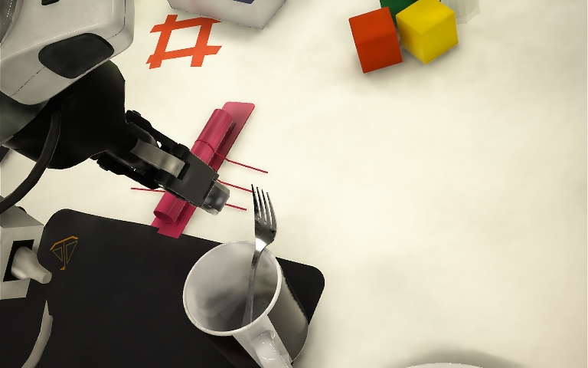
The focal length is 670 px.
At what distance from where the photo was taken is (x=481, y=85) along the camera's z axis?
29.57 inches

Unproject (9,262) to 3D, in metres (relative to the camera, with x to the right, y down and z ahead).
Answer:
(-0.134, 0.037, 0.315)

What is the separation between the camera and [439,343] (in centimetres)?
59.1

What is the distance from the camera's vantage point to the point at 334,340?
62.1 cm

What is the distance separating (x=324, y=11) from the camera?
906 mm

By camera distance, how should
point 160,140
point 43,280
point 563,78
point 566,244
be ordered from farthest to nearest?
point 563,78
point 566,244
point 160,140
point 43,280

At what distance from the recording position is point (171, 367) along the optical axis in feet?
2.135

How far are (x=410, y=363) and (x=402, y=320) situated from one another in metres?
0.041

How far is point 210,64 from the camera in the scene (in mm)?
908

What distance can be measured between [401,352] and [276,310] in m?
0.128

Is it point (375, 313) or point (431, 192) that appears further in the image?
point (431, 192)

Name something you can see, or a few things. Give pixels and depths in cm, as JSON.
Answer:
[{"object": "silver fork", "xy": [261, 233], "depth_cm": 57.3}, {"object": "red cube", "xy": [385, 43], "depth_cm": 78.0}, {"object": "dark pink roll", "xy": [220, 133], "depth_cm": 79.6}, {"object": "yellow cube", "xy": [421, 19], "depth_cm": 76.8}]

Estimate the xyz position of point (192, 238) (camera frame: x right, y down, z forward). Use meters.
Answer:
(-0.112, 0.059, 0.738)

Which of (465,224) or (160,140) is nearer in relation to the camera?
(160,140)

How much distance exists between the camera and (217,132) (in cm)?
79.2

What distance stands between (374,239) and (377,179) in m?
0.075

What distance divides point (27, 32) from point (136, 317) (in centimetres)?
44.3

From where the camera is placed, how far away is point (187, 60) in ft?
3.047
